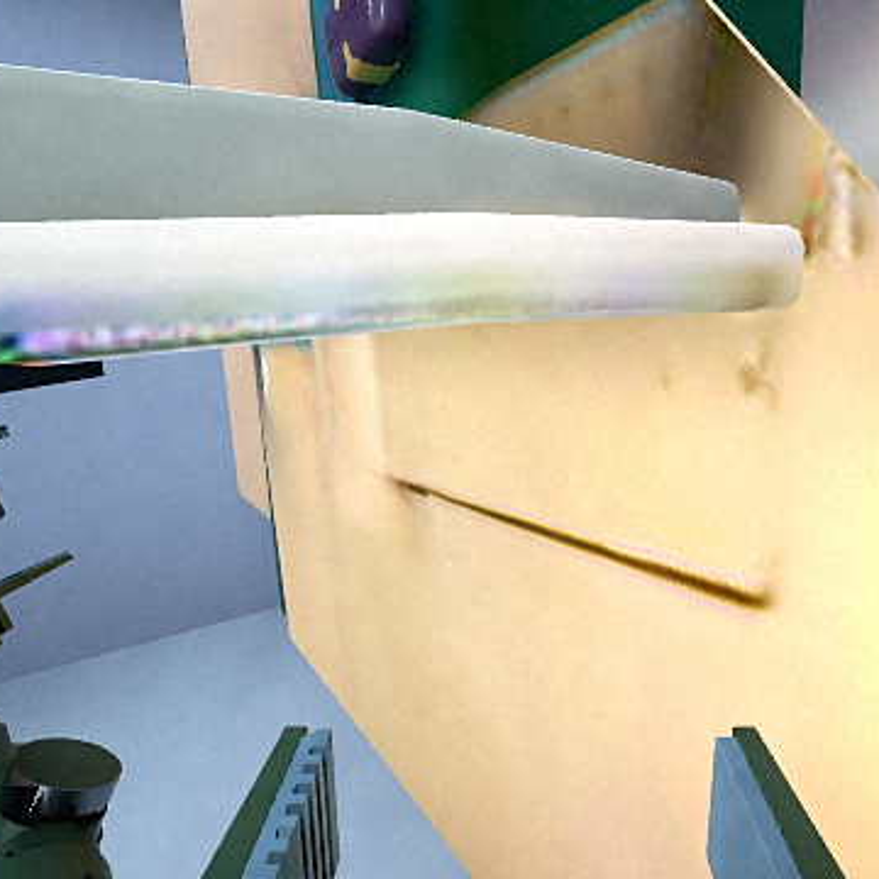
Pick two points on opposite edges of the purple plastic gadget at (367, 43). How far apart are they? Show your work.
True size ≈ 4.6 cm
Edges: (341, 27), (397, 61)
Size in pixels = √((397 − 341)² + (61 − 27)²) = 66 px
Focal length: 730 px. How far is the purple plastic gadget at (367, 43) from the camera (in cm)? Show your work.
Depth = focal length × true size ÷ size in pixels = 730 × 4.6 ÷ 66 = 50.9 cm
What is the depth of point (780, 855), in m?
0.090
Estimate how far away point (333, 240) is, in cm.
15.1
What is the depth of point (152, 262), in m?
0.133
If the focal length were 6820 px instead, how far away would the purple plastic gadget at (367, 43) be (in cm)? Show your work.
Depth = focal length × true size ÷ size in pixels = 6820 × 4.6 ÷ 66 = 475.3 cm
